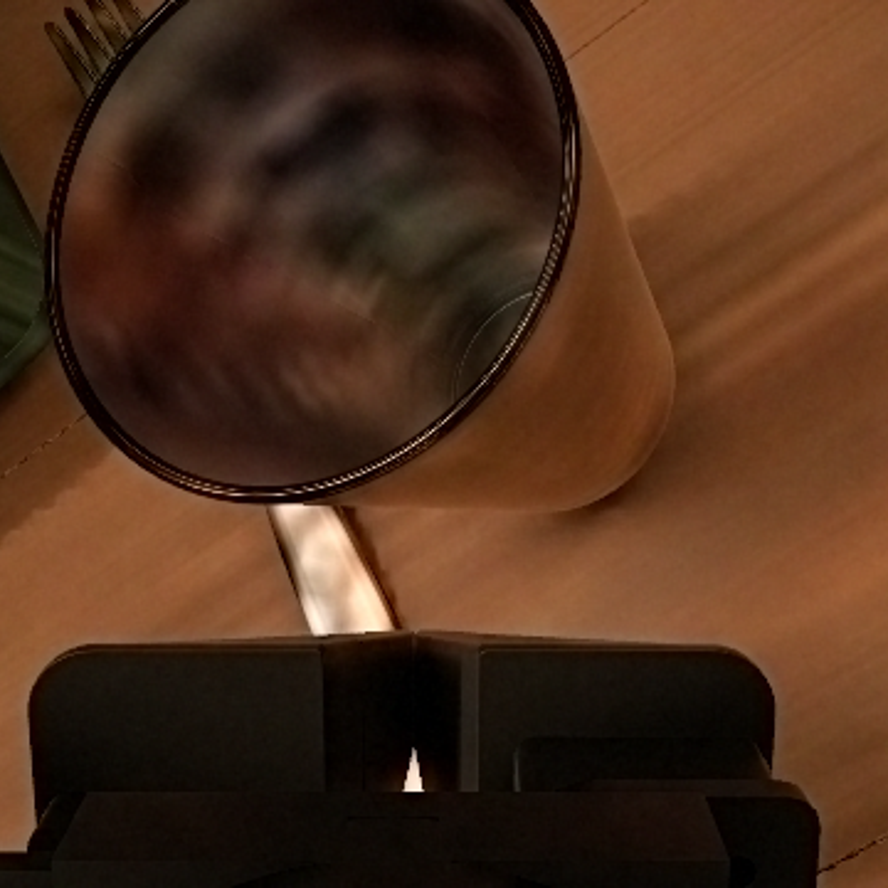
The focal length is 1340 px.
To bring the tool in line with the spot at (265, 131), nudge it left.
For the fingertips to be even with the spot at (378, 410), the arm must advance 43 millimeters.
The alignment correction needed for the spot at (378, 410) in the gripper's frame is 8 millimeters left and 29 millimeters up.
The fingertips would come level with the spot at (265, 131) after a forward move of 17 millimeters.
